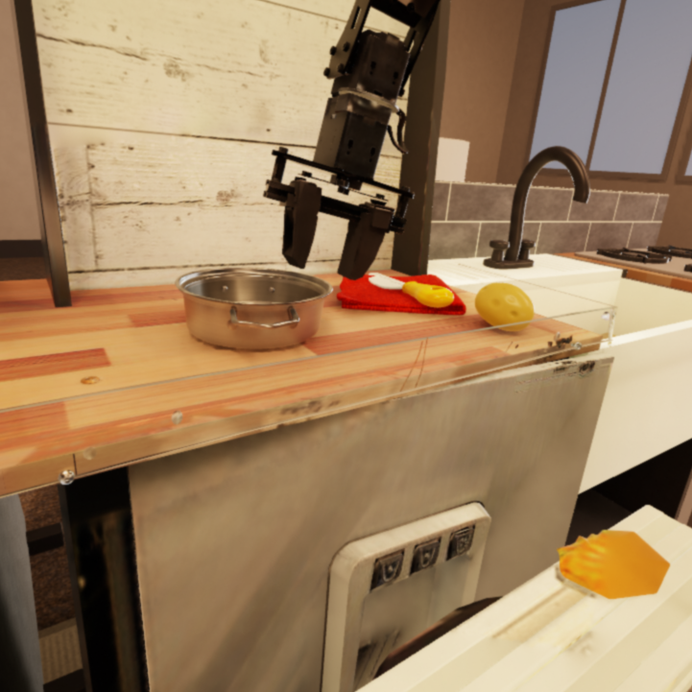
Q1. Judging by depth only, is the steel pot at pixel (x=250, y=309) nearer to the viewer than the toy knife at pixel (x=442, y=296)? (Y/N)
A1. Y

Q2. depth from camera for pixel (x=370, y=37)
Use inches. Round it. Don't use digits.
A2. eleven inches

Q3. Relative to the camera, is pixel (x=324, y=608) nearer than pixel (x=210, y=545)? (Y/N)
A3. N

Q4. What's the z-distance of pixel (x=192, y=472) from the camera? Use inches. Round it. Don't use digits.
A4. nine inches

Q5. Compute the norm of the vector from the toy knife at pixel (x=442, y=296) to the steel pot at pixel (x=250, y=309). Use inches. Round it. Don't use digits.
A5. six inches

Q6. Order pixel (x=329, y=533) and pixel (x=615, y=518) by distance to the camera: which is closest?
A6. pixel (x=329, y=533)

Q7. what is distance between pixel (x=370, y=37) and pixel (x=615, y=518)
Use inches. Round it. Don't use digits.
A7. twenty-seven inches

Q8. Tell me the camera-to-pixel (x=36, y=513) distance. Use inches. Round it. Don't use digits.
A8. thirty-six inches

